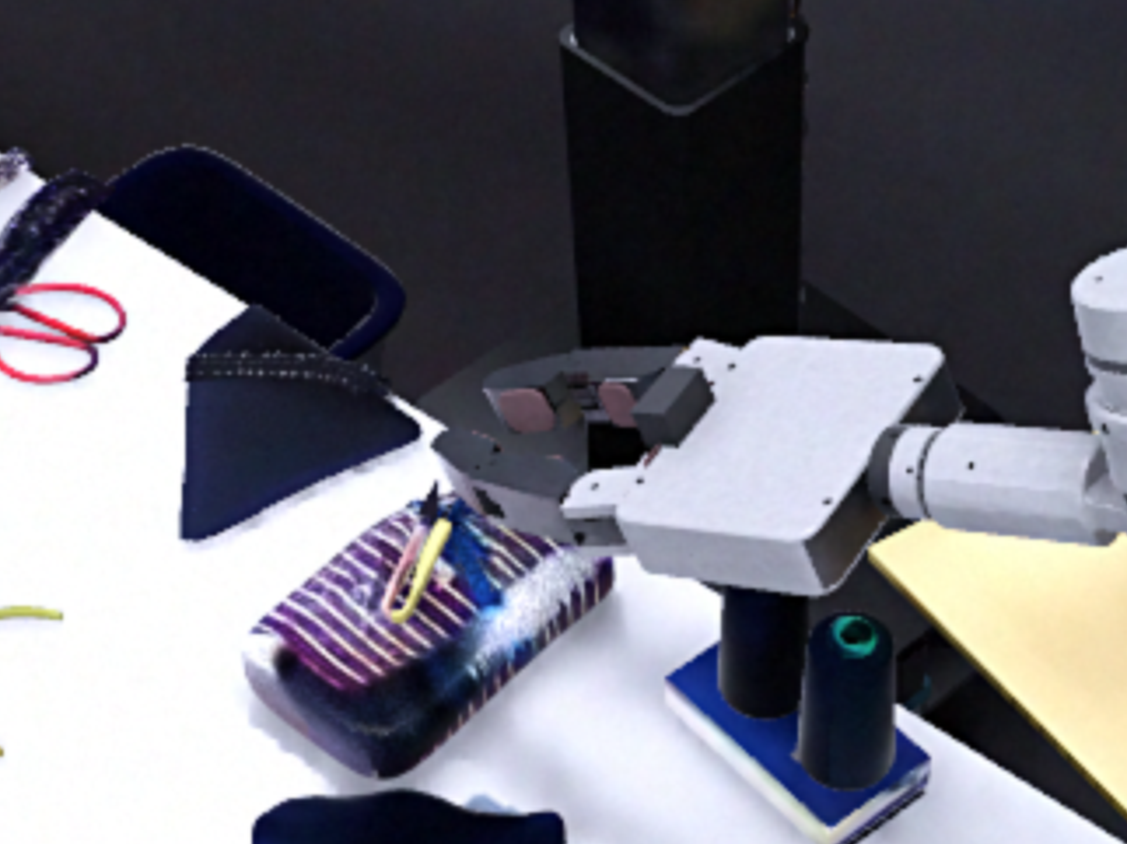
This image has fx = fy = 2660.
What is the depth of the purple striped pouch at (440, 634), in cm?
168.1
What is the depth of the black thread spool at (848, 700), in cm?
148.4
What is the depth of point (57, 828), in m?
1.637
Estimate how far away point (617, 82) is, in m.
2.007
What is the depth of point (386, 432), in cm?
181.7
